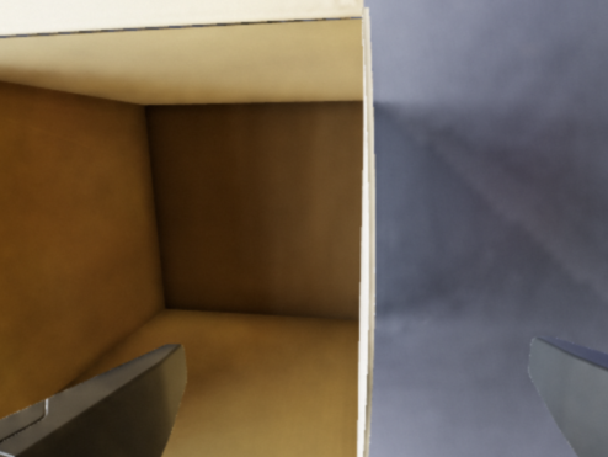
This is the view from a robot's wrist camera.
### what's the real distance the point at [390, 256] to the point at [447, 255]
3.4 centimeters

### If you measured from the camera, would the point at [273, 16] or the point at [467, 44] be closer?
the point at [273, 16]

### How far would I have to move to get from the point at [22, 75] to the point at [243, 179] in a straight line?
12.5 centimeters

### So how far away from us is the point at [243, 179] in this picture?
25.9 centimeters

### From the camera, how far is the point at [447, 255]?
24.9 centimeters

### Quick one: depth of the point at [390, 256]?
25.5 centimeters

